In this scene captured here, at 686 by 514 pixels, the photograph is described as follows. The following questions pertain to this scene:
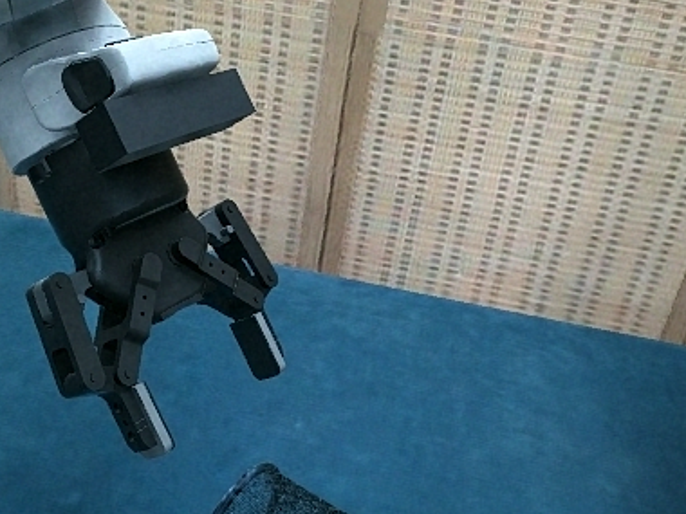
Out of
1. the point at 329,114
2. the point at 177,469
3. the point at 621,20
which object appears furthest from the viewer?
the point at 329,114

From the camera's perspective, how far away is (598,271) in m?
1.135

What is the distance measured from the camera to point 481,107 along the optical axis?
105.2 centimetres

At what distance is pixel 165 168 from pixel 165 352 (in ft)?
0.964

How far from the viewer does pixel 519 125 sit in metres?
1.056

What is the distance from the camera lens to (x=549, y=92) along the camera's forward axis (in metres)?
1.030

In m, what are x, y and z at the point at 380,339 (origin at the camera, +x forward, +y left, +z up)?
(0.758, -0.032, -0.073)

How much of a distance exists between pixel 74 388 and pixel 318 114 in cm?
72.5

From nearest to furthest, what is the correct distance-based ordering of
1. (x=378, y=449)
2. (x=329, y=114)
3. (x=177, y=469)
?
1. (x=177, y=469)
2. (x=378, y=449)
3. (x=329, y=114)

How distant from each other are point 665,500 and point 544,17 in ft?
1.866

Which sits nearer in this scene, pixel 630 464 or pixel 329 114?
pixel 630 464

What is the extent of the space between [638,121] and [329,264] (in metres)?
0.434

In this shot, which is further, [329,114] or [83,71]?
[329,114]

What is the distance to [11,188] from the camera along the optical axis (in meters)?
1.231

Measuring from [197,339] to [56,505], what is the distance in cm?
20.3

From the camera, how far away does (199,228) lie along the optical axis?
47.8 cm

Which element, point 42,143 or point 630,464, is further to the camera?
point 630,464

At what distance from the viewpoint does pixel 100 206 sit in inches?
16.49

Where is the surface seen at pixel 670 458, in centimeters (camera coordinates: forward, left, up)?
(68.1, -25.1, -15.5)

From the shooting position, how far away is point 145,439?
1.377ft

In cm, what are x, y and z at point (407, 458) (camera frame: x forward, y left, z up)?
(63.6, -4.6, -14.8)

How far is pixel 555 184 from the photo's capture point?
1.086 meters

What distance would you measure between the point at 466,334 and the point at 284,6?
1.582ft
